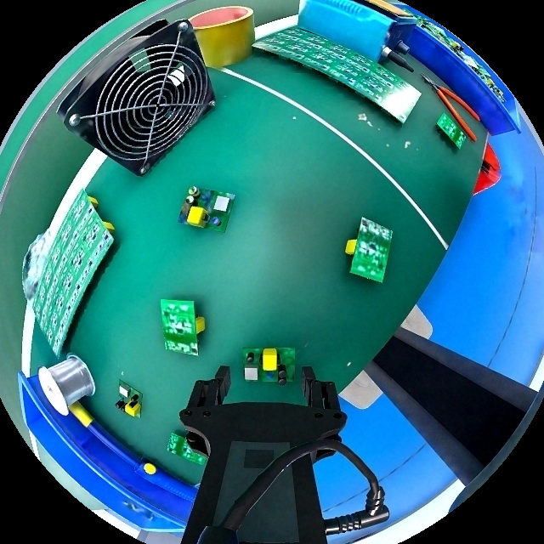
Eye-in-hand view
1. Going 60 mm along the direction the fingers point: short of point (x=201, y=473) still? (Y/N)
N
2. Give the distance from the end effector fingertips to the circuit board seen at (x=269, y=363). Measure in millimetres.
That's about 12 mm.
3. I need the approach-axis distance from the fingertips to point (x=218, y=212). Measure in millimetres.
I'd say 21 mm.
4. Do you know how far the fingertips are from point (x=410, y=281) in millimetres?
Roughly 166 mm.
5. quick check: point (x=201, y=473) left or right of the tool tip
Left, I think.
